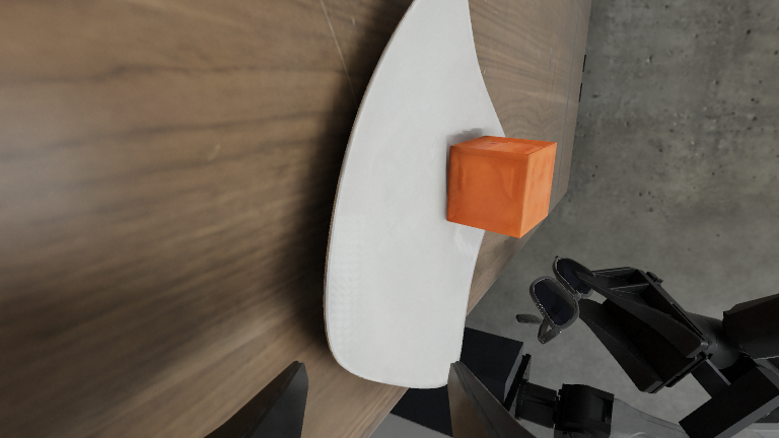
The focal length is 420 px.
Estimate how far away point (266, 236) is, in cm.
15.4
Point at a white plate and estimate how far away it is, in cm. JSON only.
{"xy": [400, 173], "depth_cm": 23.0}
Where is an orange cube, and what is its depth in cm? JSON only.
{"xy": [518, 191], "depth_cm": 26.4}
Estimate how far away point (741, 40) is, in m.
0.890
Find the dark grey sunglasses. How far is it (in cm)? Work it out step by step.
Location: (556, 312)
Opposite edges: (535, 279), (578, 317)
Size in pixels = sqrt((578 - 535)^2 + (317 - 279)^2) = 57 px
True size: about 4.9 cm
Depth = focal length * true size / size in pixels = 420 * 4.9 / 57 = 36.1 cm
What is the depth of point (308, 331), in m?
0.185
